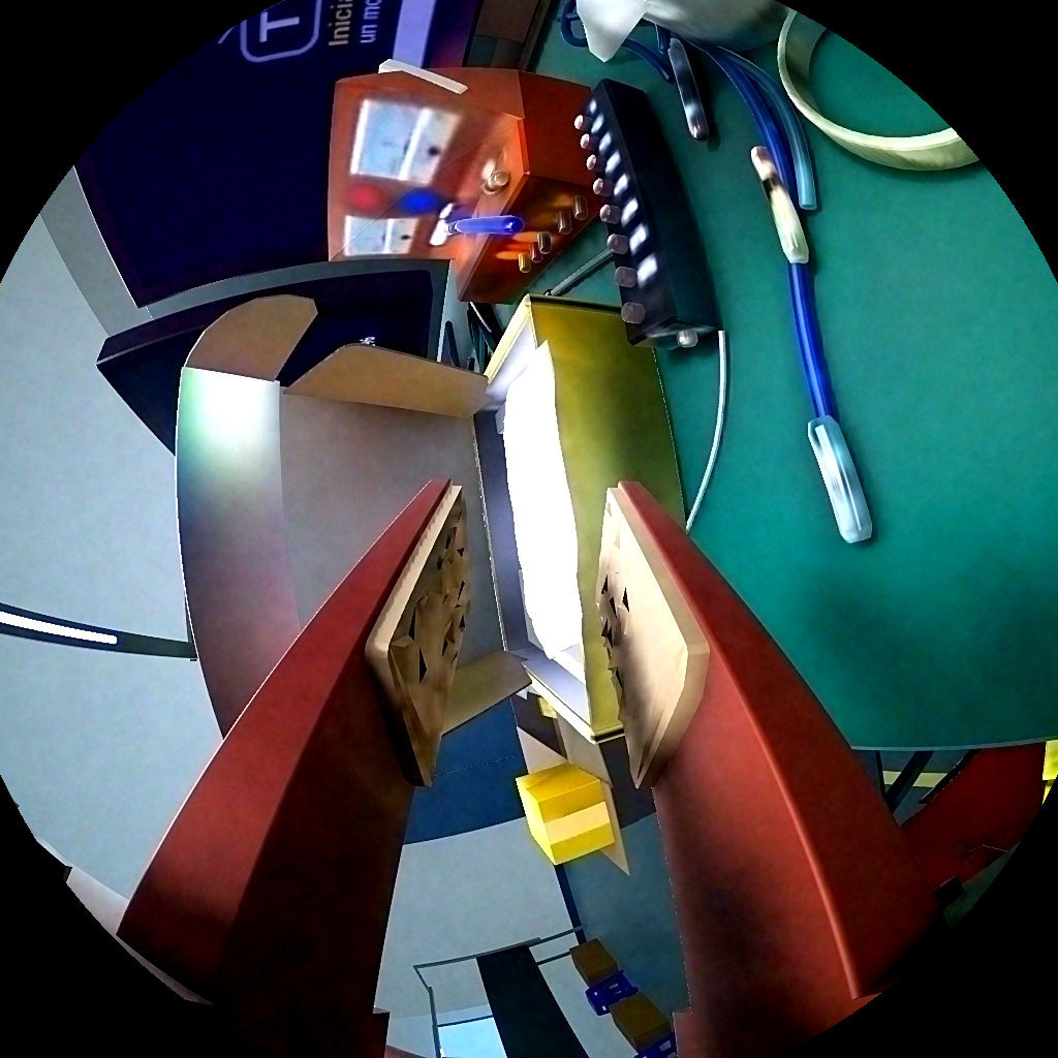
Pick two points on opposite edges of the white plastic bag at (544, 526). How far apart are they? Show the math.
True size ~ 13.8 cm
Opposite edges: (523, 371), (562, 654)
Size in the image = sqrt((562 - 523)**2 + (654 - 371)**2) = 286 px
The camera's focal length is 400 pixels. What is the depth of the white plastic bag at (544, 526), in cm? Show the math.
Depth = focal length * true size / size in the image = 400 * 13.8 / 286 = 19.3 cm
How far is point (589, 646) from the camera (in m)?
0.170
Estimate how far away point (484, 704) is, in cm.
22.4
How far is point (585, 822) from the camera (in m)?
0.796
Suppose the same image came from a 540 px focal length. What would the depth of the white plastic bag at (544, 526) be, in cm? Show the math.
Depth = focal length * true size / size in the image = 540 * 13.8 / 286 = 26.1 cm
